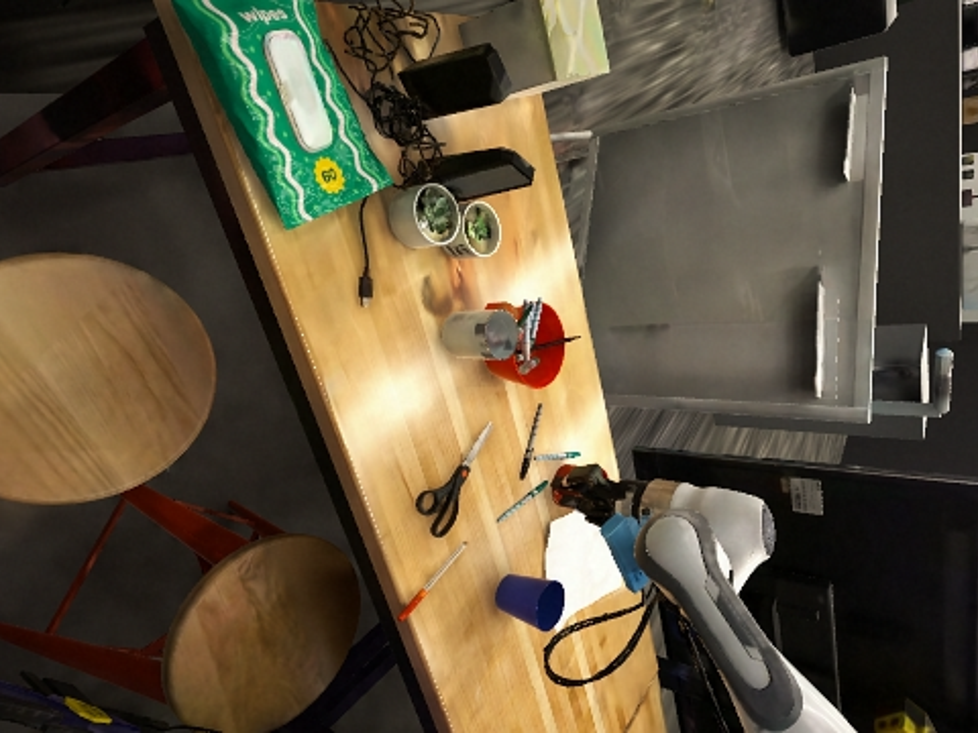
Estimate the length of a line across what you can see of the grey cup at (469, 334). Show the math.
Real size ≈ 11.2 cm
Edges: (442, 334), (519, 334)
Size in pixels = 519 − 442 = 77 px
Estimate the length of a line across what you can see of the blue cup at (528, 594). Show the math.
Real size ≈ 11.4 cm
Edges: (501, 581), (562, 612)
Size in pixels = √((562 − 501)² + (612 − 581)²) = 68 px
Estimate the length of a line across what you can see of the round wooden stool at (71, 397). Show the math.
Real size ≈ 32.8 cm
Edges: (71, 252), (71, 504)
Size in pixels = 504 − 252 = 252 px
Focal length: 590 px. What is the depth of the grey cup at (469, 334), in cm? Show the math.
Distance from the camera = focal length × real size ÷ size in pixels = 590 × 11.2 ÷ 77 = 85.8 cm
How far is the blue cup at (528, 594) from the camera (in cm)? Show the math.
Distance from the camera = focal length × real size ÷ size in pixels = 590 × 11.4 ÷ 68 = 98.9 cm
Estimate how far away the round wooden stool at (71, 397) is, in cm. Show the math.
Distance from the camera = focal length × real size ÷ size in pixels = 590 × 32.8 ÷ 252 = 76.8 cm
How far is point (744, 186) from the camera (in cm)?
213.2
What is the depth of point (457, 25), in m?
0.885
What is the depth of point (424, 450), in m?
0.852
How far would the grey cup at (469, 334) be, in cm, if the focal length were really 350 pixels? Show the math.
Distance from the camera = focal length × real size ÷ size in pixels = 350 × 11.2 ÷ 77 = 50.9 cm
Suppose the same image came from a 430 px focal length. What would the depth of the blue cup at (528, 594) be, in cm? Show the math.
Distance from the camera = focal length × real size ÷ size in pixels = 430 × 11.4 ÷ 68 = 72.1 cm
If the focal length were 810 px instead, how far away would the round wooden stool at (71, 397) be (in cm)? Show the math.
Distance from the camera = focal length × real size ÷ size in pixels = 810 × 32.8 ÷ 252 = 105.4 cm
